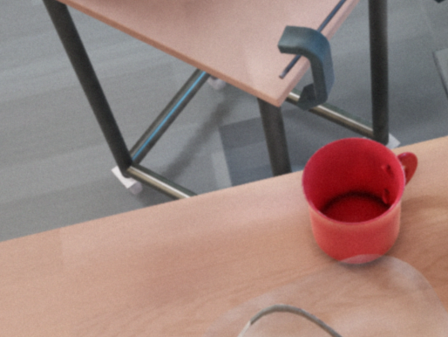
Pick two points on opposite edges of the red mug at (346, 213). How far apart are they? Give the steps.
Physical size ≈ 11.0 cm
Opposite edges: (334, 259), (368, 138)
Apparent size = √((368 − 334)² + (259 − 138)²) = 126 px
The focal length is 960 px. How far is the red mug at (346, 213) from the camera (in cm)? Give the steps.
Depth = focal length × physical size / apparent size = 960 × 11.0 / 126 = 83.8 cm
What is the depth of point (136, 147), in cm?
193.8
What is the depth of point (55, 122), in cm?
213.7
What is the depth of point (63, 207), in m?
2.02
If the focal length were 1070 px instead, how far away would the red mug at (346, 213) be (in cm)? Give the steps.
Depth = focal length × physical size / apparent size = 1070 × 11.0 / 126 = 93.4 cm
